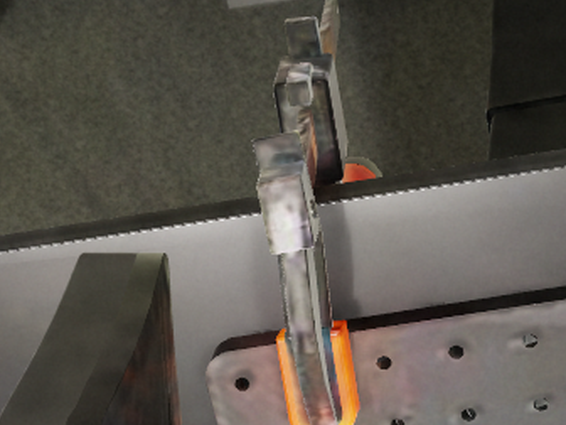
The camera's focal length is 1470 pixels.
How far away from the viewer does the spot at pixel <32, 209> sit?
It's 1.61 m away.

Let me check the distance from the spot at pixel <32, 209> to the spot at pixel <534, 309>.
It comes to 1.16 m.

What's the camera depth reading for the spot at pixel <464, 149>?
Roughly 1.52 m.

